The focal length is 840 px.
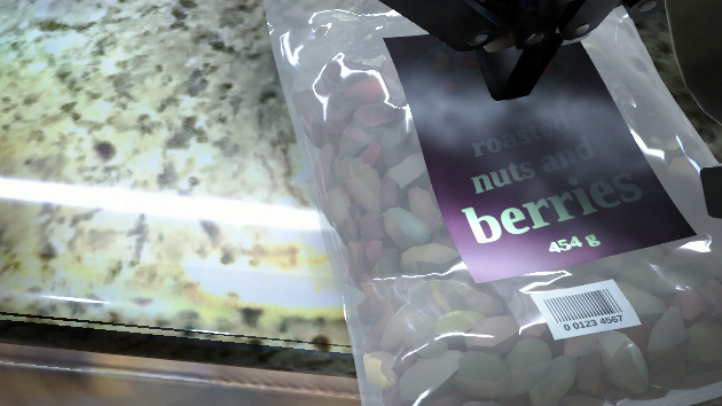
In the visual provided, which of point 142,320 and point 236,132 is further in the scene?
point 236,132

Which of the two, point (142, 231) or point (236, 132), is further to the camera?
point (236, 132)

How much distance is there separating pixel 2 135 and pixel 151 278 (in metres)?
0.097

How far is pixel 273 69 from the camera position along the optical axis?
367 millimetres

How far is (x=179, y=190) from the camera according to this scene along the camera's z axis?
328 millimetres

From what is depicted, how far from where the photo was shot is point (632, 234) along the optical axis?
250 millimetres

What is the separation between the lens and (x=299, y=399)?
0.410m

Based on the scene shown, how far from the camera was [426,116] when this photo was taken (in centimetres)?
28.0

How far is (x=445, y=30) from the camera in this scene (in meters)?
0.207

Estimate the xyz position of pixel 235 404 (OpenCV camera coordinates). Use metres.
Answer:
(-0.063, 0.101, 0.423)

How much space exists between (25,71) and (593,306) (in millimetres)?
261

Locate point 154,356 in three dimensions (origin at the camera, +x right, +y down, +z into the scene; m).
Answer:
(-0.076, 0.056, 0.308)

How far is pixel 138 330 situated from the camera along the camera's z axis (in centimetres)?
30.1

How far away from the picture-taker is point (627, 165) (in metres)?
0.263

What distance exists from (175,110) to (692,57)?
0.290 m

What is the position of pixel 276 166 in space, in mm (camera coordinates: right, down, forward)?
(-34, -14, 335)

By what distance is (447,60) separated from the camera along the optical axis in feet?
0.969

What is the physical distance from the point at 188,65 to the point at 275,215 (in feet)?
0.296

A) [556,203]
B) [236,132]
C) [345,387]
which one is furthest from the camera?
[345,387]

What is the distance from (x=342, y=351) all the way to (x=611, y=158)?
113 mm

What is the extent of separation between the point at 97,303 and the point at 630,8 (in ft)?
0.668

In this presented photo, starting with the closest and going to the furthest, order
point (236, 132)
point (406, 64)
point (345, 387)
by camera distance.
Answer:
point (406, 64) < point (236, 132) < point (345, 387)
